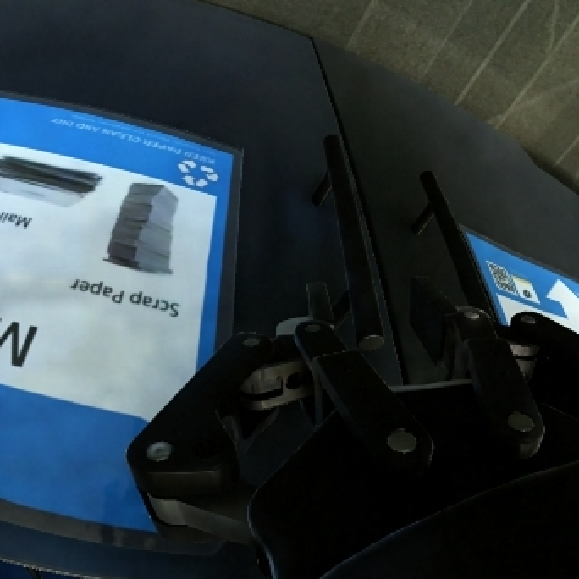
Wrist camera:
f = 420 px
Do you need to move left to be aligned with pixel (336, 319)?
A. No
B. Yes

B

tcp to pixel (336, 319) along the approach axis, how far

17 millimetres

